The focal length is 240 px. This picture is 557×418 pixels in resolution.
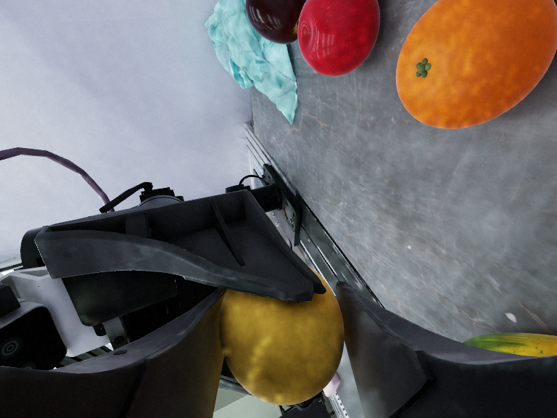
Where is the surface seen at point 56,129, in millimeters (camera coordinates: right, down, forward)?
(-537, -192, 589)

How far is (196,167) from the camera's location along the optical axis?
31.89 inches

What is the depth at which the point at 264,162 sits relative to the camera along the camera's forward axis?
71.1cm

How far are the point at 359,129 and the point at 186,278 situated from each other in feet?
0.880

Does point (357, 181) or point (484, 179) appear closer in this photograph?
point (484, 179)

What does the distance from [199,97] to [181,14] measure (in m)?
0.181

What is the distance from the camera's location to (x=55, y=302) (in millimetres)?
137

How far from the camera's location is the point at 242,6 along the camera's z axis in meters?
0.412

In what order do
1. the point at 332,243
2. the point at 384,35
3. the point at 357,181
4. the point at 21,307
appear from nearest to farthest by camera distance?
the point at 21,307 < the point at 384,35 < the point at 357,181 < the point at 332,243

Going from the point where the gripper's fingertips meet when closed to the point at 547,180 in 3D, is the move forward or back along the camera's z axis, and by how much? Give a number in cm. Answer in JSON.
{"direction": "forward", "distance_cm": 1.8}

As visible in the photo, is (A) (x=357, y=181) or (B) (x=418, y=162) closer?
(B) (x=418, y=162)

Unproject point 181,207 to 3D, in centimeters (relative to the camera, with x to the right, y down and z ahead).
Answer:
(-5.4, -0.1, 13.5)

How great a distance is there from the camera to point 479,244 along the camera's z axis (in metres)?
0.203

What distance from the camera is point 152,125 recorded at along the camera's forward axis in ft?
2.202

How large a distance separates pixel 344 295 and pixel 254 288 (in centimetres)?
5.0

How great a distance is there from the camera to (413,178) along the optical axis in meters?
0.246

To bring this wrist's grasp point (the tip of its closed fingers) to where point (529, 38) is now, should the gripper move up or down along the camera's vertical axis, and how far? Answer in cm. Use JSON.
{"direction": "up", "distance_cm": 11.8}

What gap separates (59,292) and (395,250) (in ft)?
1.024

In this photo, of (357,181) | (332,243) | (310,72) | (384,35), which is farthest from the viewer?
(332,243)

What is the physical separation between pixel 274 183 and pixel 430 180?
0.380m

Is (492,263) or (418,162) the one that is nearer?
(492,263)

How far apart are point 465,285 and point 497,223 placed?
0.237ft

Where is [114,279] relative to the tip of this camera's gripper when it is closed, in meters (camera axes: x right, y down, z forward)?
(-0.092, -0.001, 0.001)

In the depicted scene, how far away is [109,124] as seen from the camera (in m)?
0.627

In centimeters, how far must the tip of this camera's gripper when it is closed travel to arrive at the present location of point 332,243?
32.2

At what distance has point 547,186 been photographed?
0.154 meters

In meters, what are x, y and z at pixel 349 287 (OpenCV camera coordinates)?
(0.036, 0.040, 0.123)
